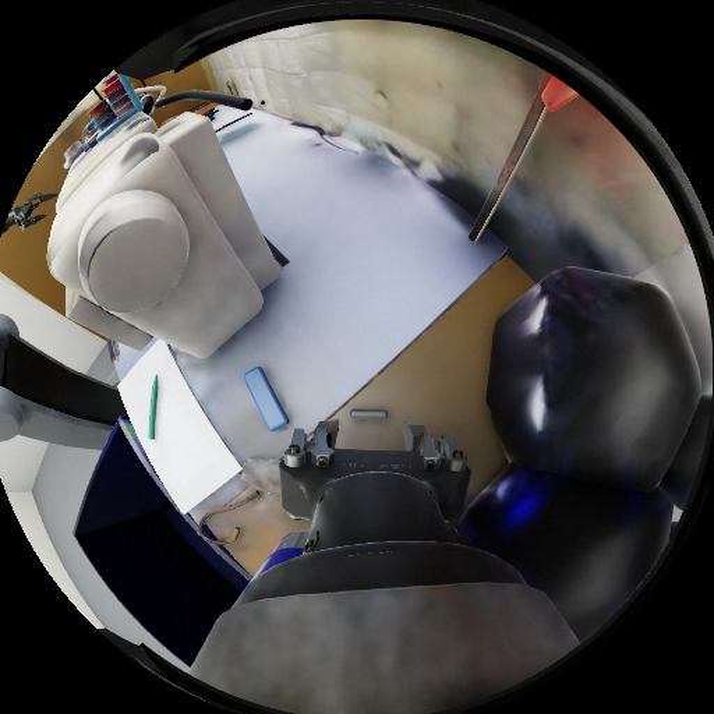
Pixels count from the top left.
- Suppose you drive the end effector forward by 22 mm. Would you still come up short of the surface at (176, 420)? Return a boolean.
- false
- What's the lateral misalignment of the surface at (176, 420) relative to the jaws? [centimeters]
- Roughly 22.3 cm to the left.
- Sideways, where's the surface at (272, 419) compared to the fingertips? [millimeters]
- 95 mm to the left, more or less.
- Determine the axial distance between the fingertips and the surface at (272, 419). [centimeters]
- Close to 1.0 cm.
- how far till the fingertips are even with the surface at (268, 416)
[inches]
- Still 0.4 in.
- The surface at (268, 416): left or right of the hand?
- Hmm, left.
